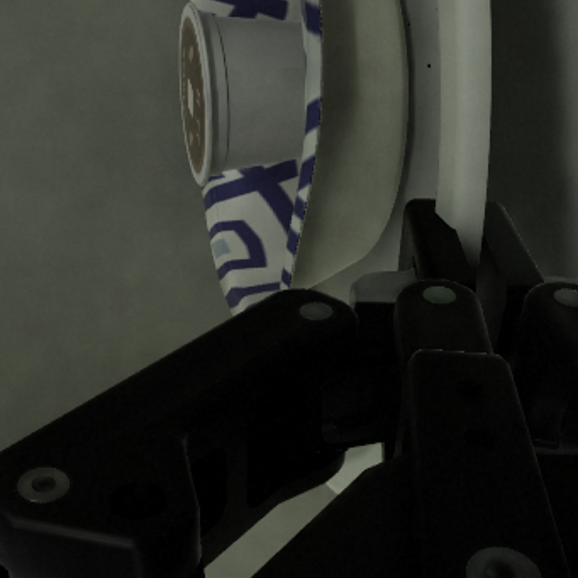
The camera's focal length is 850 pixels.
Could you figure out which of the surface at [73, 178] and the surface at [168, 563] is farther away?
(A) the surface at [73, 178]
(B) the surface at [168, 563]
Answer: A
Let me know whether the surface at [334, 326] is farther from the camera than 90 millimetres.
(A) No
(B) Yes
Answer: B
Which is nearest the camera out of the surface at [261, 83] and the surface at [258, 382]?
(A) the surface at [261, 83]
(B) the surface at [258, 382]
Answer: B
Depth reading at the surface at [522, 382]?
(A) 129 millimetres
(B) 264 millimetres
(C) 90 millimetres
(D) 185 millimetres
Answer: A
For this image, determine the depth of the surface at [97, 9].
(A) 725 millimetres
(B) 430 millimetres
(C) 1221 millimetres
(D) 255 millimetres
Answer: B
